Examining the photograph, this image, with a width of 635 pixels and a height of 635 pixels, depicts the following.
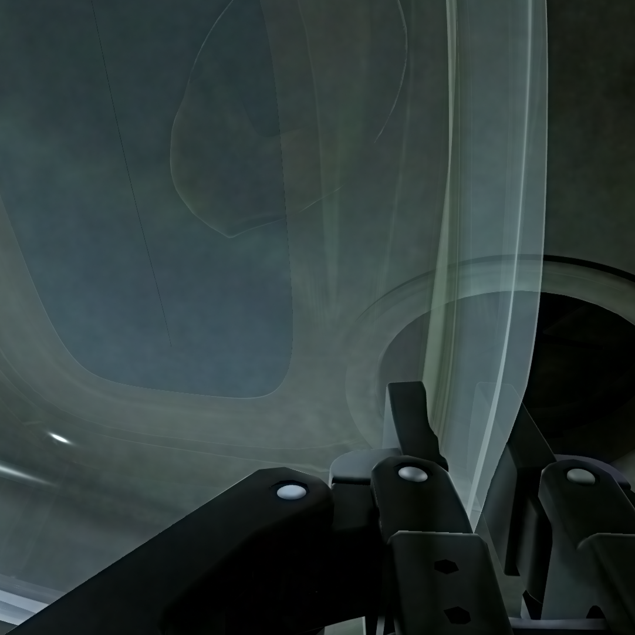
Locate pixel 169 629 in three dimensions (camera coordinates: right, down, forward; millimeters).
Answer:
(-17, 35, 94)

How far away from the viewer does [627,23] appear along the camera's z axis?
16.2 centimetres

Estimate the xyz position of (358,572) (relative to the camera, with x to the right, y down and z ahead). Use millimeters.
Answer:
(6, 39, 126)

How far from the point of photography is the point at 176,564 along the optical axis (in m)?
0.102

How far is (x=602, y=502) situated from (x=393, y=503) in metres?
0.031

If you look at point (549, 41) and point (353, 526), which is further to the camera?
point (549, 41)

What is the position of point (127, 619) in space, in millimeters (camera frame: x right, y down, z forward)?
(-21, 34, 92)

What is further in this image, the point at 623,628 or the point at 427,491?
the point at 427,491

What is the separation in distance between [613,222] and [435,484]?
0.102 metres

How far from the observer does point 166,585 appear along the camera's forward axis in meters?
0.098

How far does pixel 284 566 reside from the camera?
117 millimetres

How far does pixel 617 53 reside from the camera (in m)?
0.167

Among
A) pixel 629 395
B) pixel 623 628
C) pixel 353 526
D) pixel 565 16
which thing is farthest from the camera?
pixel 629 395

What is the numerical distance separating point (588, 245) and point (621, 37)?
5.4cm

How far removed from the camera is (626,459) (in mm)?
260

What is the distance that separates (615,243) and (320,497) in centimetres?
11.8

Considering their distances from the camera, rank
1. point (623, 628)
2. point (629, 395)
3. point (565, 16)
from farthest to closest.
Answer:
1. point (629, 395)
2. point (565, 16)
3. point (623, 628)

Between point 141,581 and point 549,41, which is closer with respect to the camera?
point 141,581

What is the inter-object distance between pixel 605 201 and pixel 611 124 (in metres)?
0.021

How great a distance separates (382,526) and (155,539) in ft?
0.101

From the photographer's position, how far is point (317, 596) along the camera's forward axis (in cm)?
12.4

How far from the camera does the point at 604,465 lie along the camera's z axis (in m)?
0.141

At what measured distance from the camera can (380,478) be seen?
4.84 inches
